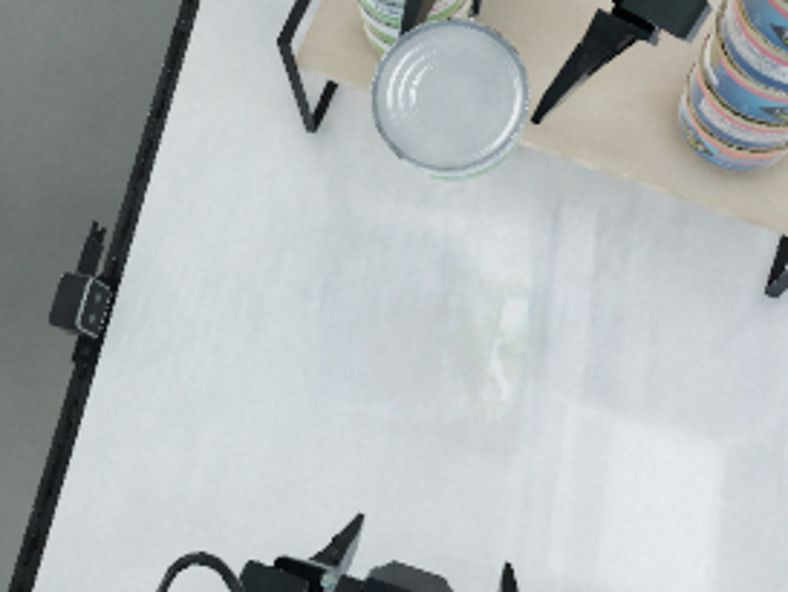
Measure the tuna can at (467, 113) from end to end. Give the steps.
Physical size ~ 8.8 cm
Edge pixels: (395, 42), (509, 155)
Size in pixels = sqrt((509 - 395)**2 + (155 - 42)**2) = 161 px
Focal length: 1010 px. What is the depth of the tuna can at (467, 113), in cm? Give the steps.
Depth = focal length * physical size / size in pixels = 1010 * 8.8 / 161 = 55.2 cm
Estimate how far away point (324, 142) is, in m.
0.909
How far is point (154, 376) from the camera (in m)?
0.851
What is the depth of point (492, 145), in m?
0.535
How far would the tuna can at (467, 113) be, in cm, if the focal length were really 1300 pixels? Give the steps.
Depth = focal length * physical size / size in pixels = 1300 * 8.8 / 161 = 71.1 cm
